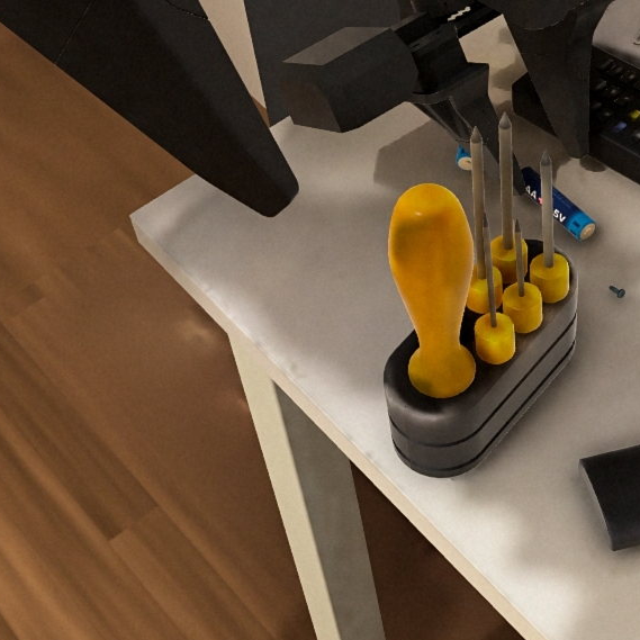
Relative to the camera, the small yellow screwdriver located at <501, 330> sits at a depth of 496mm.
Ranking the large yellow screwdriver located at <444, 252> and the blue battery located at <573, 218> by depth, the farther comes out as the blue battery.
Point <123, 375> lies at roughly 1512mm from the camera.
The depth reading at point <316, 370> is 570mm.
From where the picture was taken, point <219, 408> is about 1463mm away.
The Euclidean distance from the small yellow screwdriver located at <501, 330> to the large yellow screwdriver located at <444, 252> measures 74mm.
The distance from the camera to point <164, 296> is 1580mm.
